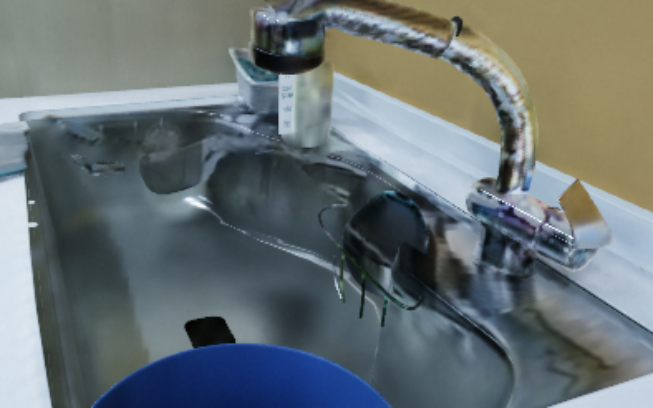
- the surface at (314,385) distance to camera: 18.4 cm.
- measured depth of the faucet at (282,24): 44.9 cm.
- the sponge tray at (252,92) camera range: 108.7 cm.
- est. distance the sponge tray at (252,92) to the faucet at (282,24): 65.0 cm.
- Euclidean distance the surface at (410,299) to the surface at (314,385): 43.0 cm.
- the surface at (592,53) depth estimate: 65.9 cm.
